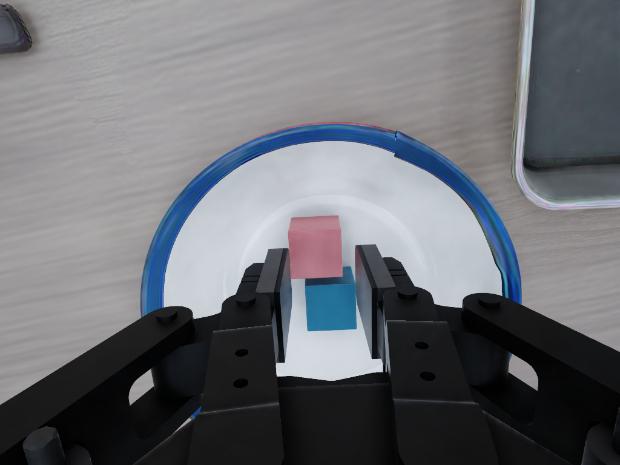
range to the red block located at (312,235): 6.7 inches
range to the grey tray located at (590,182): 7.2 inches
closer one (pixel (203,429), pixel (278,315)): Pixel (203,429)
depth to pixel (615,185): 7.1 inches
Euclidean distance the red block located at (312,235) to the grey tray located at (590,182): 4.5 inches
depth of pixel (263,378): 3.0 inches
